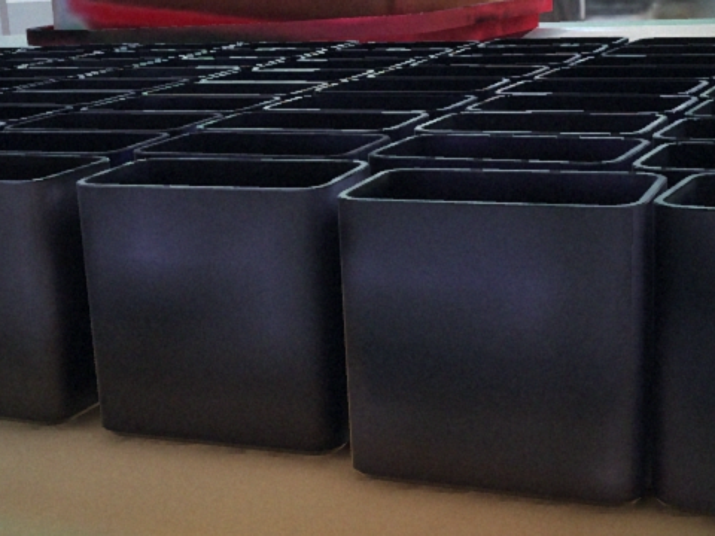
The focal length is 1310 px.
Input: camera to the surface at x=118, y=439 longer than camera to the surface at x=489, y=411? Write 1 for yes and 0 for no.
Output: 1
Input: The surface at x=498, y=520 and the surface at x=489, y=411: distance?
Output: 18 millimeters
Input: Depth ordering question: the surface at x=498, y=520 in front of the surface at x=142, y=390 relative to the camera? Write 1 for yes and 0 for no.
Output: 1
